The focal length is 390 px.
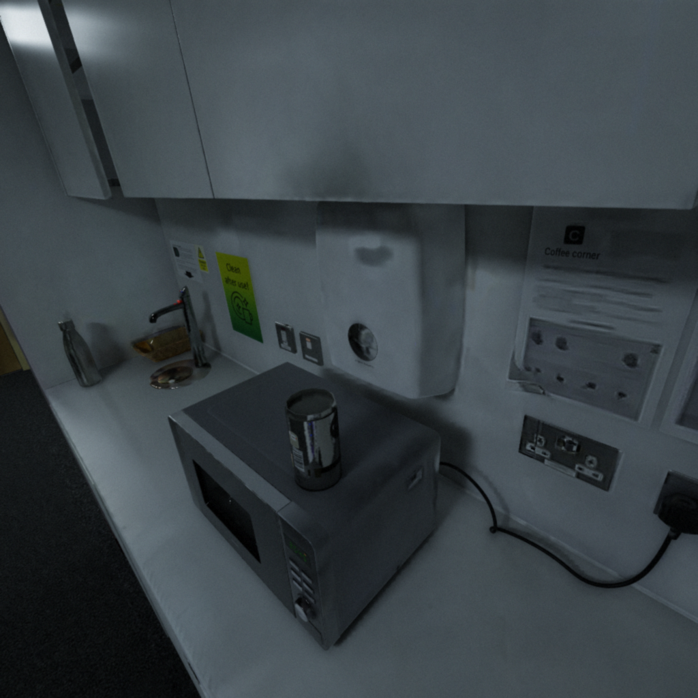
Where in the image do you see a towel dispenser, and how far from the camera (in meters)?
(410, 274), 0.591 meters

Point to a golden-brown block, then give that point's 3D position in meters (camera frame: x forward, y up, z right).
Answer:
(176,351), at (1.596, -0.010, -0.705)

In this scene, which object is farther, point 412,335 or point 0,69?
point 0,69

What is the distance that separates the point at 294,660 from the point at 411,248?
0.65 m

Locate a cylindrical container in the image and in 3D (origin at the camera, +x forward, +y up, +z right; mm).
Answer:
(306, 418), at (508, -90, -56)

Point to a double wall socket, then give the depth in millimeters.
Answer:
(572, 458), 650 millimeters

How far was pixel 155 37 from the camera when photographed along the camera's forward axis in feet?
1.87

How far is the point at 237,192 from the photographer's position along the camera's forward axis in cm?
56.7

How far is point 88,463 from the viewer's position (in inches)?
41.11

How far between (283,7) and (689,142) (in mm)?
377

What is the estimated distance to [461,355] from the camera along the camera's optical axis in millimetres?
740

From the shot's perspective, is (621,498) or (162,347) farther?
(162,347)

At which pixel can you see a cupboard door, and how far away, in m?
(144,66), 0.624 m

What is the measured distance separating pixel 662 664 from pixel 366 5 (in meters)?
0.88

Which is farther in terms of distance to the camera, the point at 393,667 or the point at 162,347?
the point at 162,347

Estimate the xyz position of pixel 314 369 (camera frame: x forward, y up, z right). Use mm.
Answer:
(1134, -61, -100)

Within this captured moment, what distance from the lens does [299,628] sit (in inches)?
24.98

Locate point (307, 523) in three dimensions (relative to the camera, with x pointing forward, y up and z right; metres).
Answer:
(0.513, -0.229, -0.054)

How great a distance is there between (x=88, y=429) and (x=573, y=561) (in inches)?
51.11

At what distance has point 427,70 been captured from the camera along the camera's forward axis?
30.7cm

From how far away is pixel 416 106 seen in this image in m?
0.33

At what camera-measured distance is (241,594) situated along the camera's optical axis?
0.69 m

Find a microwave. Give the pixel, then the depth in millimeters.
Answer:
(273, 516), 543 millimeters
